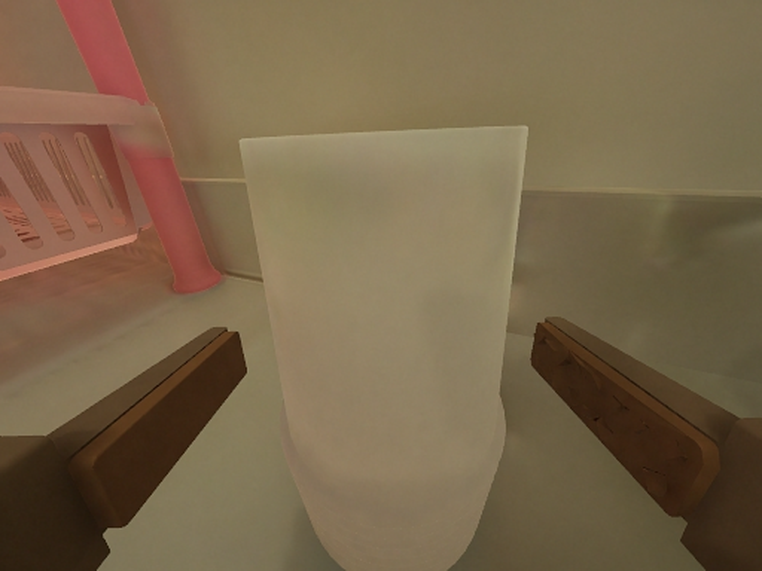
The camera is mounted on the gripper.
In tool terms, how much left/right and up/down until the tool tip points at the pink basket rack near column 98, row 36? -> It needs 17.5 cm left and 13.2 cm up.
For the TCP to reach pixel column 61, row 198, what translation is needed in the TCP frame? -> 20.5 cm left, 3.7 cm up and 11.8 cm forward from the fingertips.
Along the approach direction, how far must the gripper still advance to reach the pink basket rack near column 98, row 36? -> Roughly 14.2 cm.
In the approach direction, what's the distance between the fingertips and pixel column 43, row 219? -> 10.9 cm along the approach axis.
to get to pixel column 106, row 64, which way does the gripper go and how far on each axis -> The fingertips need to go 17.6 cm left, 11.8 cm up and 14.3 cm forward.
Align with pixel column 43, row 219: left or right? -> left
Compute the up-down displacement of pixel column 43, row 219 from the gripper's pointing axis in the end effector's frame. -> 2.5 cm up in the wrist view.
